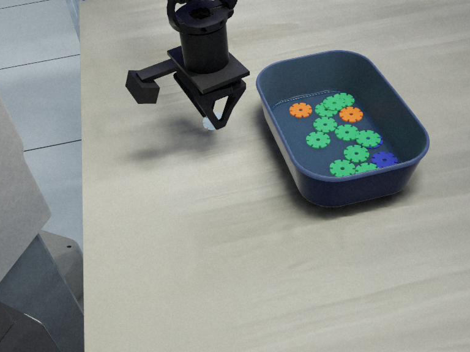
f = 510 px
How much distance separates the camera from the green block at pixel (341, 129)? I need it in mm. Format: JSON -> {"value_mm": 717}
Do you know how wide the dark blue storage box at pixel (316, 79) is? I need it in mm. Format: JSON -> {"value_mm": 172}
